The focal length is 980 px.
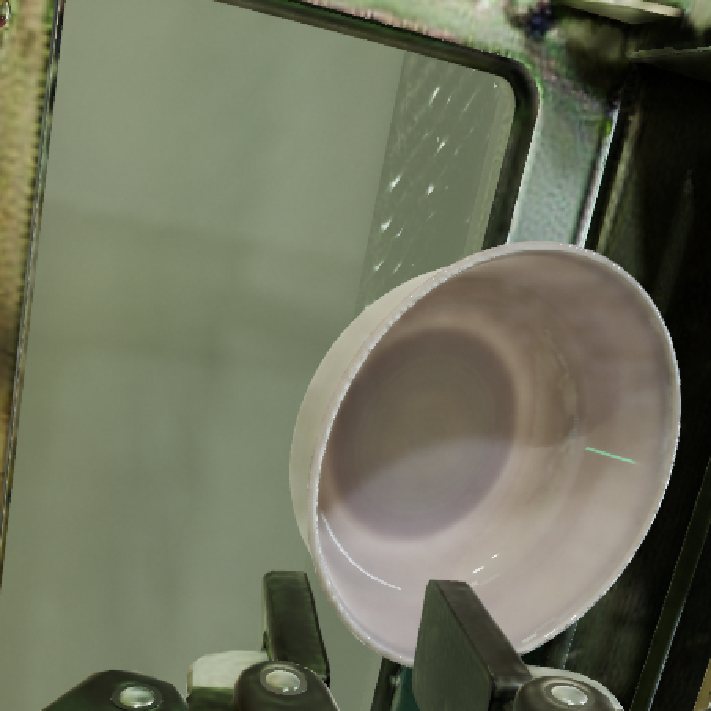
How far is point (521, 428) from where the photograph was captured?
1.030ft

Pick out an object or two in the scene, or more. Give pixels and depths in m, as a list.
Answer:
- pink bowl (554, 411): 0.314 m

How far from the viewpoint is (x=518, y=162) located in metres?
0.302

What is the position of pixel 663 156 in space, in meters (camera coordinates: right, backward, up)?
(0.088, -0.325, 0.056)

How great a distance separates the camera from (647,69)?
31.5 centimetres

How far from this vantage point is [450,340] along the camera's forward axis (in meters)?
0.294

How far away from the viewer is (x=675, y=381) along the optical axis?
28.9 cm

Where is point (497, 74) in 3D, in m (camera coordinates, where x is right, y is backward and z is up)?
(0.036, -0.297, 0.074)

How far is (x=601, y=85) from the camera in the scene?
12.16 inches

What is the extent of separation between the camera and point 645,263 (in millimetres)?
331

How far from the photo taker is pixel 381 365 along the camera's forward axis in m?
0.284
